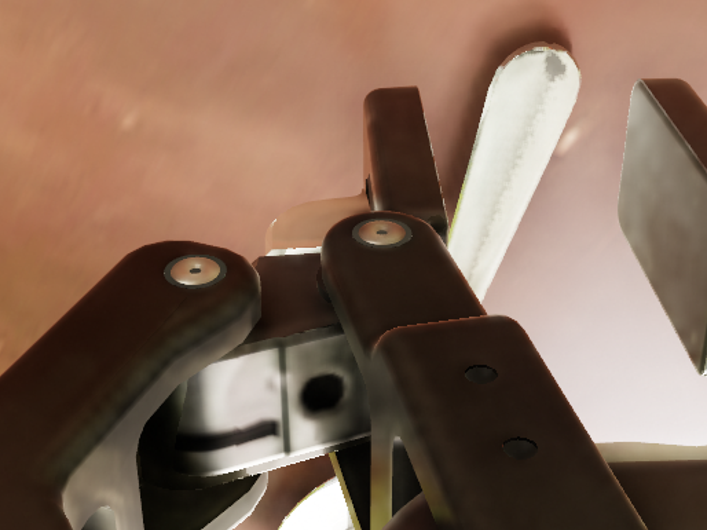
Measured from the camera, the teaspoon at <519, 110> is 7.3 inches away.
Relative to the camera, the spot at pixel <345, 201> sits at a depth of 5.6 inches.
The 3D distance between the teaspoon at <519, 110> and the spot at pixel <345, 201> comes to 2.1 inches.
From the lens, the spot at pixel <472, 160> is about 7.5 inches away.
